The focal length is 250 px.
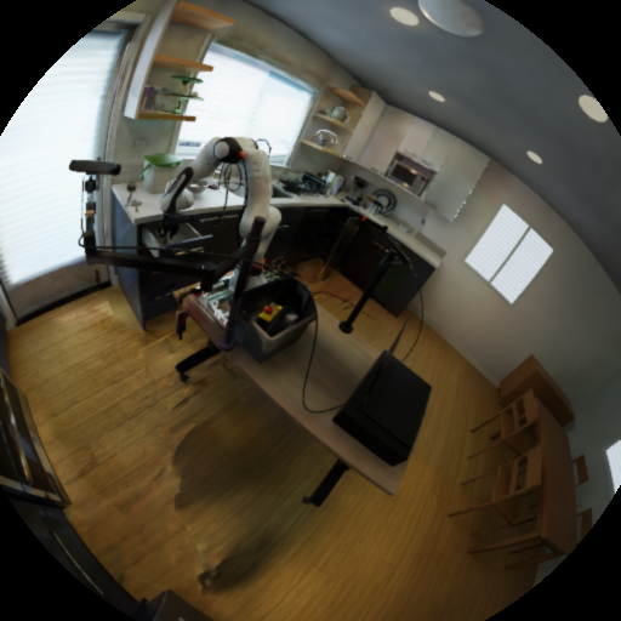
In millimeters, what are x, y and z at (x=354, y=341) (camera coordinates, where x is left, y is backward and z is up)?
(-220, -1198, -154)

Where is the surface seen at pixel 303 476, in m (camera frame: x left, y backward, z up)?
(0.041, -1.286, -1.030)

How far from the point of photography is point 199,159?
797 mm

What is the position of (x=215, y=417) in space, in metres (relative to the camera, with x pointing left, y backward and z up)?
(0.595, -1.353, -0.671)

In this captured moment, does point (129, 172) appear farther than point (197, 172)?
Yes

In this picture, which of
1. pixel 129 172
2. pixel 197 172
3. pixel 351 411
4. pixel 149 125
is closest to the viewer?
pixel 351 411

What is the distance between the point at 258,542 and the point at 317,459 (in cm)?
67.6

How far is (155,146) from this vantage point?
1215mm

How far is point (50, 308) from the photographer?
118.0 cm

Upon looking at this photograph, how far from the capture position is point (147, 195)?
3.873 feet

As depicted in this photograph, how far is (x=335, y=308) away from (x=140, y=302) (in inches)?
76.52

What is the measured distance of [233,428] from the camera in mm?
1352

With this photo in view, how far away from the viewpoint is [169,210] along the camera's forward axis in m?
0.903

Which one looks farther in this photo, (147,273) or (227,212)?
(227,212)

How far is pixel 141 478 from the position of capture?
87.9 cm

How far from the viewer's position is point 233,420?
1394 millimetres

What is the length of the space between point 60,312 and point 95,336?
473 millimetres

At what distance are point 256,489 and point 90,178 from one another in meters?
1.571

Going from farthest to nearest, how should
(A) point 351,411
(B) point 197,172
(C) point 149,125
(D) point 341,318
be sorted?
(D) point 341,318 > (C) point 149,125 > (B) point 197,172 > (A) point 351,411

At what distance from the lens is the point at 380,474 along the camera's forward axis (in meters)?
0.703

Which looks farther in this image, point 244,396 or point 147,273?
point 244,396

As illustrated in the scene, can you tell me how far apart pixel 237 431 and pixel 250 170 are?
140.5 cm

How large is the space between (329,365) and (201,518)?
3.584 feet
